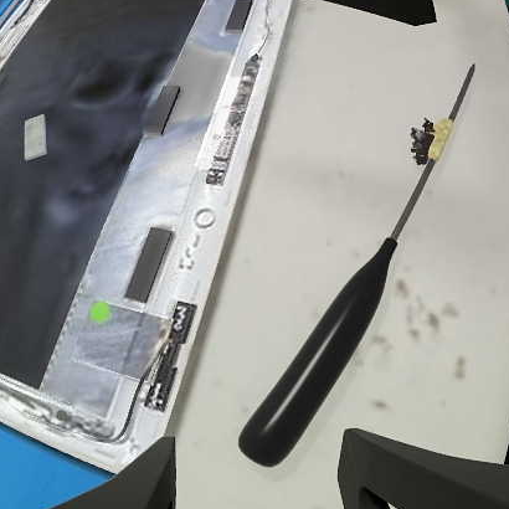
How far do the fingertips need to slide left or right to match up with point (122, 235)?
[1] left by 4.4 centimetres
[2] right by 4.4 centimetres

1

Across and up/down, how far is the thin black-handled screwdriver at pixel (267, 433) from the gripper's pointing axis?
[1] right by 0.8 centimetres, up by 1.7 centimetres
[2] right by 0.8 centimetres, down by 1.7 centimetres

2

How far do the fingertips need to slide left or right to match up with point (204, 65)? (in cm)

Left by 1.0 centimetres.

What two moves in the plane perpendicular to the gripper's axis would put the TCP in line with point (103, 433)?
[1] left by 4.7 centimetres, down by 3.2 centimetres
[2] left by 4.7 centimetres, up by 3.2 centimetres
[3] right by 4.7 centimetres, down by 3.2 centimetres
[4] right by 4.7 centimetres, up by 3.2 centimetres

1

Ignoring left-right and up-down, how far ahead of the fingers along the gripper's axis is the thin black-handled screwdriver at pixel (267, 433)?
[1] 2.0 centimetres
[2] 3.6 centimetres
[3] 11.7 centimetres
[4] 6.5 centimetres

2

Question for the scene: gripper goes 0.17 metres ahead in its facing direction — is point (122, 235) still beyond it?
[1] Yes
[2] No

2

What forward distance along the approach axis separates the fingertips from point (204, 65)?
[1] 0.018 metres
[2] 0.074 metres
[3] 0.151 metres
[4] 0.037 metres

3

